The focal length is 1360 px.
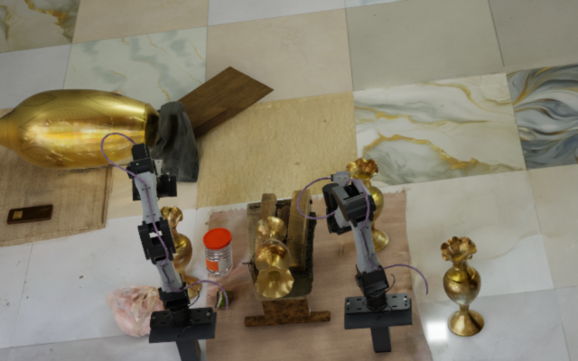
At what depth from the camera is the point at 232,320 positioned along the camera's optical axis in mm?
4516

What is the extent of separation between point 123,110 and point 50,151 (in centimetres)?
31.3

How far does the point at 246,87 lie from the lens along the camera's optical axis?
18.061 feet

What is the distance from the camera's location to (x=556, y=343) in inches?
166.89

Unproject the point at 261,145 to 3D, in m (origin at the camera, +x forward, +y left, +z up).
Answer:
(5.211, 0.105, 0.133)

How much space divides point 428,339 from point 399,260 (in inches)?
14.92

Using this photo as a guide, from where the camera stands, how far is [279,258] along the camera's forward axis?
13.586 ft

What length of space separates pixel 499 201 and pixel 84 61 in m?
2.018

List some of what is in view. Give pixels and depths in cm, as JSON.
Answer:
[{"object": "brass vase", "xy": [463, 292], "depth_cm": 418.7}, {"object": "clear jar", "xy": [216, 262], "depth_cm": 463.3}, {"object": "brown phone", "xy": [47, 209], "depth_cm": 508.0}]

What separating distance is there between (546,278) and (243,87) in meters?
1.627

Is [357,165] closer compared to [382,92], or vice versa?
[357,165]

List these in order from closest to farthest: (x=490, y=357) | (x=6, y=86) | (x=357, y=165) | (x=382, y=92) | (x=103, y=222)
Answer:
(x=490, y=357), (x=357, y=165), (x=103, y=222), (x=382, y=92), (x=6, y=86)

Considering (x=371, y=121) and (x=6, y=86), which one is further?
(x=6, y=86)

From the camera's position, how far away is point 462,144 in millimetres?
5038

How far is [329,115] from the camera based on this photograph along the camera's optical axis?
5.294 meters

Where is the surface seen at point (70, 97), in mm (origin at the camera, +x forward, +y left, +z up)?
(5103, 818, 313)

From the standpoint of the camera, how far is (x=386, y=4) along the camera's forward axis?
19.102 ft

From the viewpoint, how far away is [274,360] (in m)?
4.353
